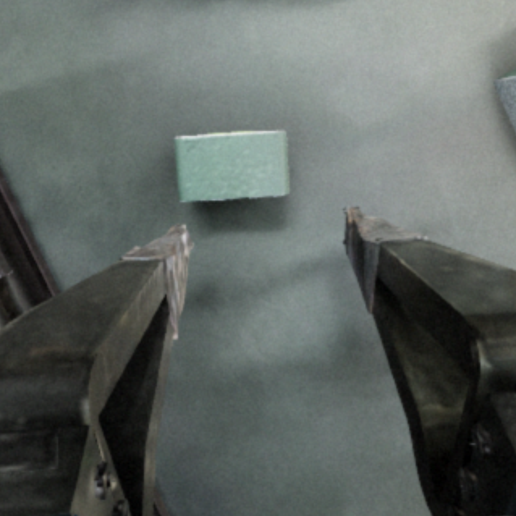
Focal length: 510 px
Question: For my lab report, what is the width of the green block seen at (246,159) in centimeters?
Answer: 2.1

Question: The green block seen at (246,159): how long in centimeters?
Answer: 3.6

